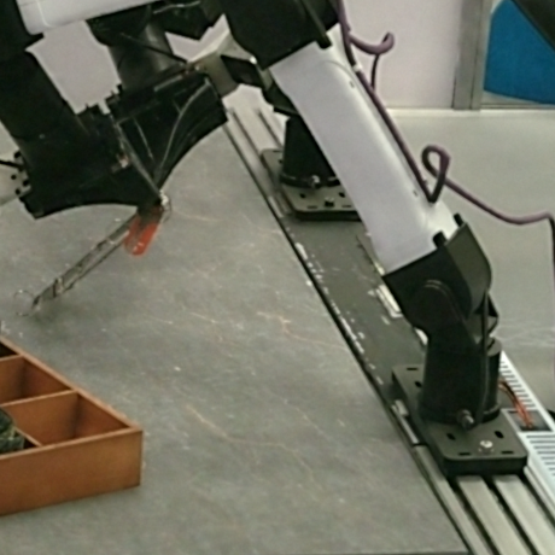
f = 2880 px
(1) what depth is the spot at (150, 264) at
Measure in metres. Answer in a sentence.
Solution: The depth at the spot at (150, 264) is 2.73 m.
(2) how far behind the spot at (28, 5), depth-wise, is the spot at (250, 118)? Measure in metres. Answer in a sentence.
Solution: The depth offset of the spot at (250, 118) relative to the spot at (28, 5) is 0.84 m.
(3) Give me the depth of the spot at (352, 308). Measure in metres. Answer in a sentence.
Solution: The distance from the camera to the spot at (352, 308) comes out to 2.64 m.
